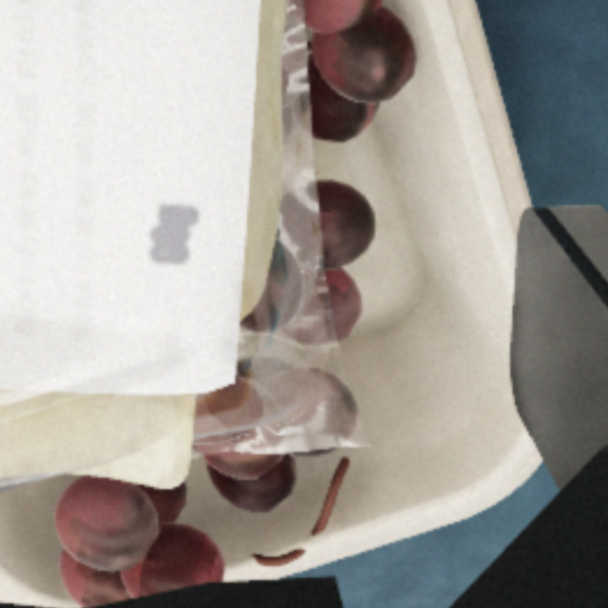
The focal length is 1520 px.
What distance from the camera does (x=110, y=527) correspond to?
0.273 metres

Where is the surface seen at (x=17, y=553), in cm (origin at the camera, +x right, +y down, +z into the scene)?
(-5.7, 5.0, 30.3)

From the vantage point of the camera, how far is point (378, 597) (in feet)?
1.245

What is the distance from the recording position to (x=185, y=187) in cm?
22.7

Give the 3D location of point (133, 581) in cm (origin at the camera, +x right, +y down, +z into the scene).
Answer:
(-3.1, 5.1, 28.1)

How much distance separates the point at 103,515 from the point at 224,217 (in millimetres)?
70

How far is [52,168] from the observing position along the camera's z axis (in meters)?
0.223

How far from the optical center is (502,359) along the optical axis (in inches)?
11.92

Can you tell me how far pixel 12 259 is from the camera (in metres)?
0.227

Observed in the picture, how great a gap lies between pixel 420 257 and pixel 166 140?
12.2 cm

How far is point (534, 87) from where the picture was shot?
0.326 m

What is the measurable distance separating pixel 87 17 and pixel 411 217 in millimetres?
124

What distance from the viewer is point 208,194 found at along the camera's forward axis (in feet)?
0.751
